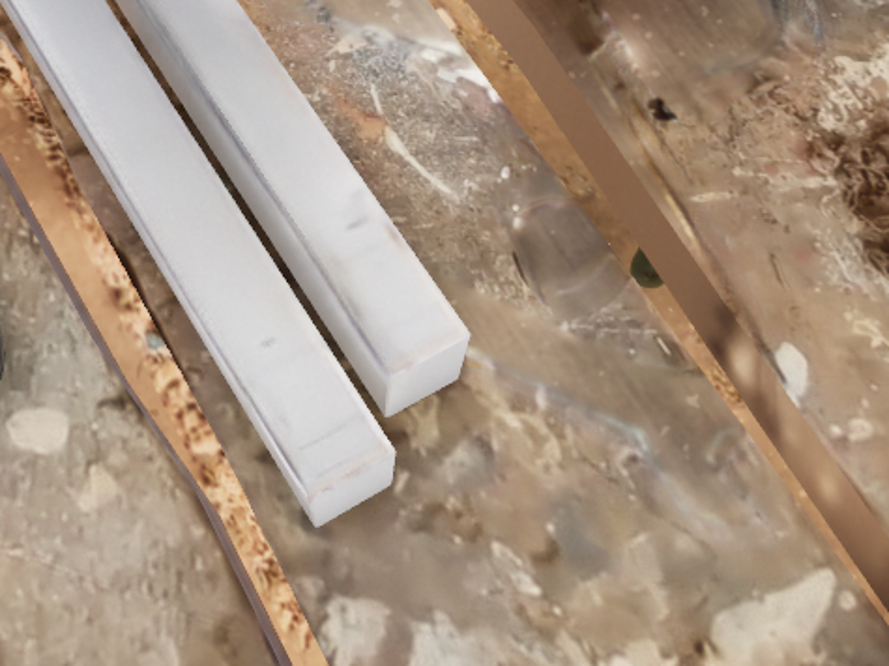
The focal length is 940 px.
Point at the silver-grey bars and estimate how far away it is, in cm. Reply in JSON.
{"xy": [255, 302], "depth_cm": 30.2}
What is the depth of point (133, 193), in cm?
31.5
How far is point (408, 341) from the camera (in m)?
0.30
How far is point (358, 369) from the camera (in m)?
0.33
